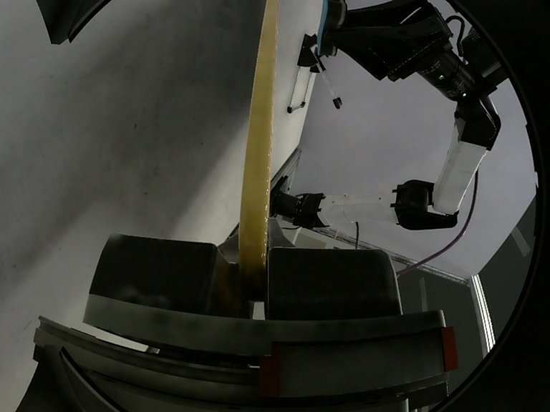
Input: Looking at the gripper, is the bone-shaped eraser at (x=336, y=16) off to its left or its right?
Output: right
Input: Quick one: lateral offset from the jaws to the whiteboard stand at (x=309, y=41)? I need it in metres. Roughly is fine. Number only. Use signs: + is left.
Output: -0.06
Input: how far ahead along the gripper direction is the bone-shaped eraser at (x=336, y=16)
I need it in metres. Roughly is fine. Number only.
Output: 0.17
